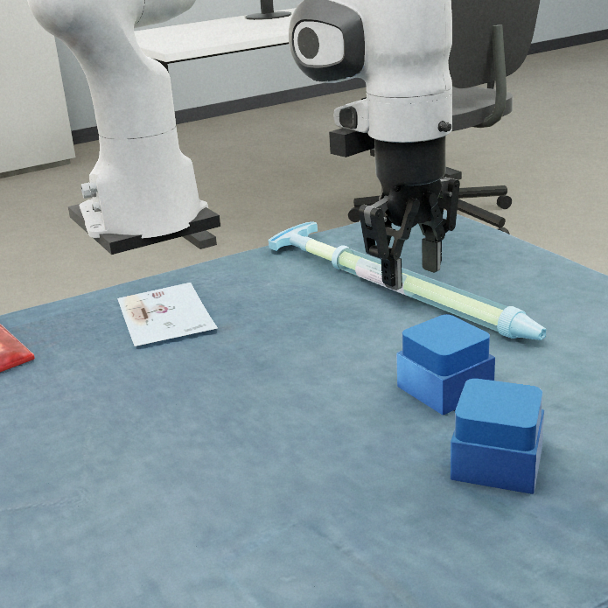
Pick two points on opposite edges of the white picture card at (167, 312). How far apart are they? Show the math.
True size ~ 9.2 cm
Opposite edges: (126, 322), (203, 305)
Size in the image = sqrt((203 - 126)**2 + (322 - 305)**2) = 79 px
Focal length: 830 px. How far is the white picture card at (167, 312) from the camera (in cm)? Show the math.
Distance = focal length * true size / size in the image = 830 * 9.2 / 79 = 96.7 cm
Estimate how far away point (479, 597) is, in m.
0.546
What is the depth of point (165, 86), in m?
1.147
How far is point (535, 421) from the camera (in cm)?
62.1
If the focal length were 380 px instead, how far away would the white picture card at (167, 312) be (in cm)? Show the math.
Distance = focal length * true size / size in the image = 380 * 9.2 / 79 = 44.3 cm
